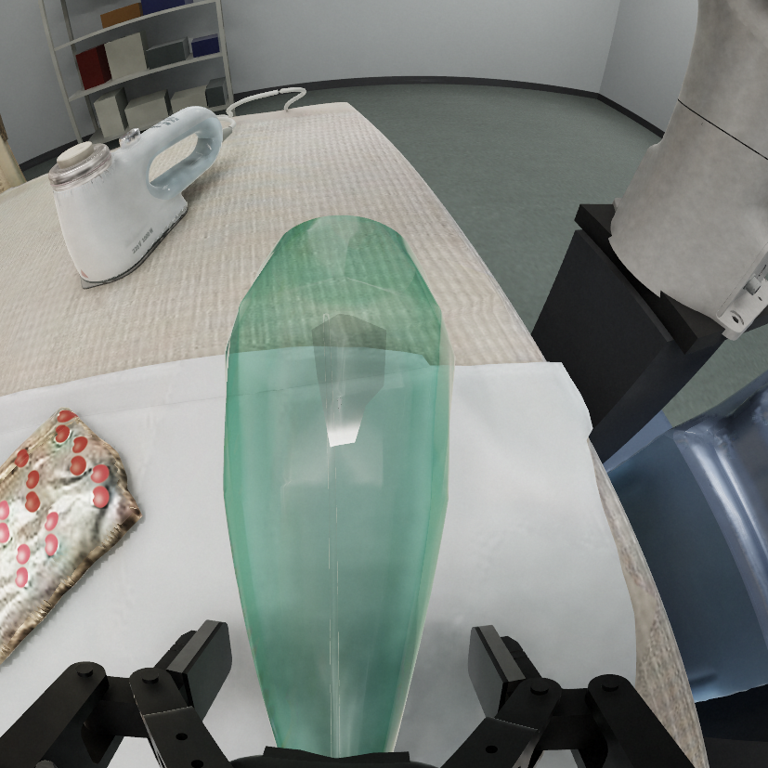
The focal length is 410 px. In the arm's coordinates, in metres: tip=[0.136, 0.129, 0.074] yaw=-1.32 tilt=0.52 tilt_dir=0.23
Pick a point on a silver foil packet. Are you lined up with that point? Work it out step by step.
Silver foil packet: pixel (44, 500)
Where the gripper would land: (350, 641)
Offset right in the image ~ -0.160 m
Offset up in the image ~ 0.044 m
Image right, in the arm's axes = (cos(yaw), sin(yaw)) = (cos(-1.32), sin(-1.32)) = (0.248, -0.969)
Image up, in the arm's axes = (-sin(yaw), cos(yaw)) = (0.969, 0.248)
Move = offset right * image right + offset up * image up = -0.160 * (0.248, -0.969) + 0.044 * (0.969, 0.248) = (0.003, 0.166) m
New position = tip + move = (0.136, 0.129) + (0.003, 0.166) = (0.139, 0.295) m
Distance to move = sqrt(0.003**2 + 0.166**2) = 0.166 m
Lined up (within 0.02 m)? 0.166 >= 0.02, so no
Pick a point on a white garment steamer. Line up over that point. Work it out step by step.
White garment steamer: pixel (123, 203)
Where the gripper would land: (350, 641)
Offset right in the image ~ -0.182 m
Offset up in the image ~ 0.261 m
Image right, in the arm's axes = (cos(yaw), sin(yaw)) = (cos(-1.32), sin(-1.32)) = (0.248, -0.969)
Image up, in the arm's axes = (-sin(yaw), cos(yaw)) = (0.969, 0.248)
Move = offset right * image right + offset up * image up = -0.182 * (0.248, -0.969) + 0.261 * (0.969, 0.248) = (0.208, 0.241) m
New position = tip + move = (0.136, 0.129) + (0.208, 0.241) = (0.344, 0.370) m
Distance to move = sqrt(0.208**2 + 0.241**2) = 0.318 m
Lined up before moving (within 0.02 m)? 0.318 >= 0.02, so no
